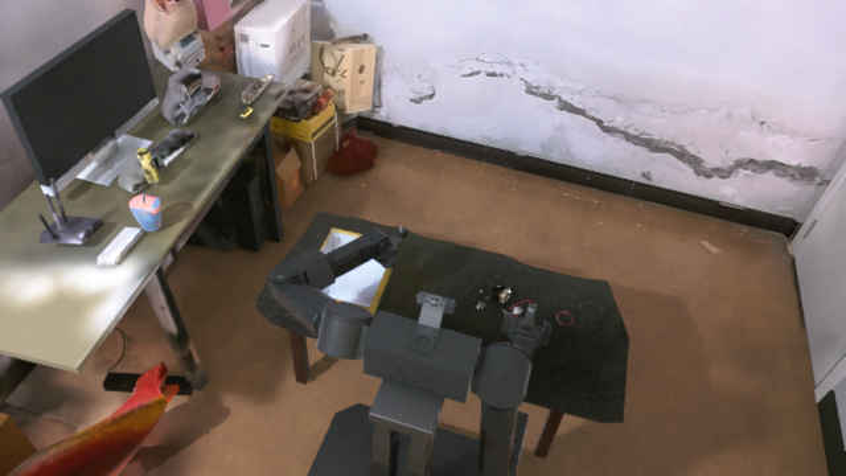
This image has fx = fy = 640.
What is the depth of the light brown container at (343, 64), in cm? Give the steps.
Physical size: about 37.6 cm
Edges: (343, 37), (343, 112)
Size in pixels = 112 - 37 = 75 px
Distance = focal length * physical size / size in pixels = 640 * 37.6 / 75 = 320.9 cm
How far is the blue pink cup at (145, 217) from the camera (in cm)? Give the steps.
Physical size: about 11.3 cm
Edges: (145, 194), (145, 231)
Size in pixels = 231 - 194 = 37 px
Distance = focal length * physical size / size in pixels = 640 * 11.3 / 37 = 195.5 cm
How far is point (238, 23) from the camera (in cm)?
278.0
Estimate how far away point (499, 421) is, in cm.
154.1
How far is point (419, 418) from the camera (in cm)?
147.3
